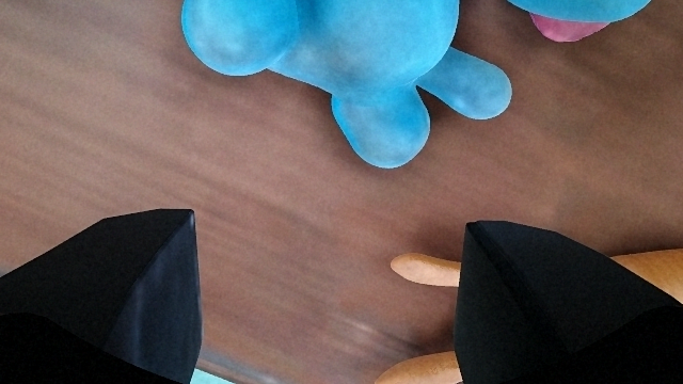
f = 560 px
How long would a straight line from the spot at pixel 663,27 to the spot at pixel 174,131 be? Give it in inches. 4.4 inches
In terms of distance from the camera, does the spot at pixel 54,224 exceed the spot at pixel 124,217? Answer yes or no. Yes
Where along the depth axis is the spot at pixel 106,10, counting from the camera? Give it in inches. 4.8 inches
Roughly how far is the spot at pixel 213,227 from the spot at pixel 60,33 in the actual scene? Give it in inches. 2.2 inches
